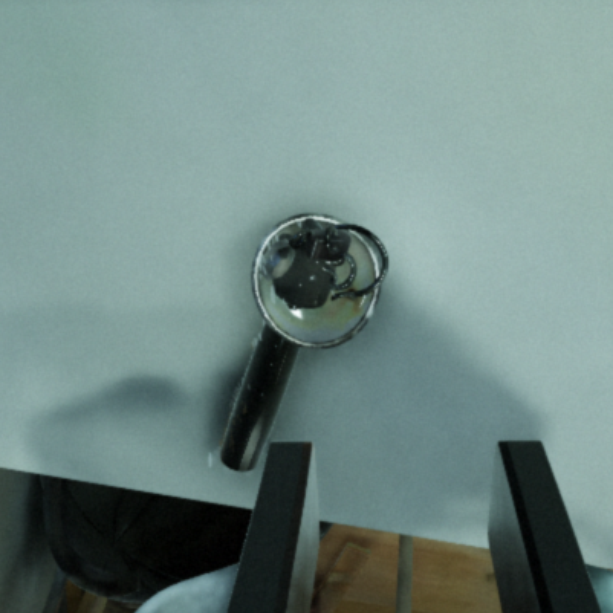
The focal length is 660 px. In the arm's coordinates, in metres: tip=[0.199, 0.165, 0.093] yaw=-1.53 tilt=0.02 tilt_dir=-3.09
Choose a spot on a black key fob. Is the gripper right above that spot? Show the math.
Black key fob: at (298, 282)
Where the gripper would land: (397, 308)
Error right in the picture: about -0.022 m
Error up in the picture: about 0.013 m
Picture right, in the arm's axes = (cos(yaw), sin(yaw)) = (cos(-1.53), sin(-1.53)) = (0.041, -0.999)
Picture up, in the arm's axes = (-sin(yaw), cos(yaw)) = (0.999, 0.041)
Move = error right * picture right + error up * picture up = -0.022 * (0.041, -0.999) + 0.013 * (0.999, 0.041) = (0.012, 0.023) m
Goal = tip + move = (0.199, 0.165) + (0.012, 0.023) = (0.211, 0.188) m
Length of the move = sqrt(0.012^2 + 0.023^2) = 0.026 m
Lined up (within 0.02 m)? 0.026 >= 0.02, so no
